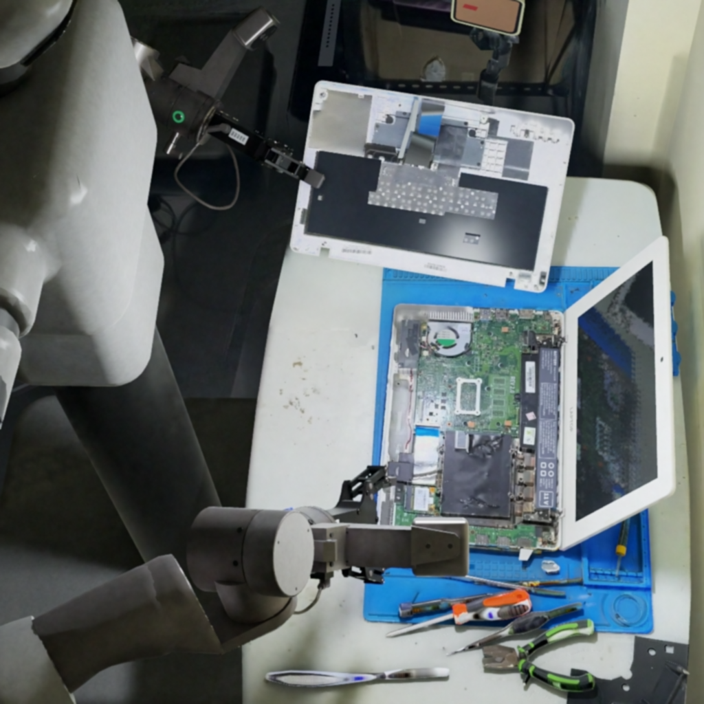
**Question:** is point (360,104) further away than 0.8 m from cam
**Answer:** yes

**Question:** How far does the white keyboard top case located at (474,184) lie from the point of view of this shot (m)?
**Answer:** approximately 1.52 m

**Question:** Tell me how far into the scene point (460,596) sits, measured from the camera. Report lengths in m.
**Answer:** approximately 1.40 m

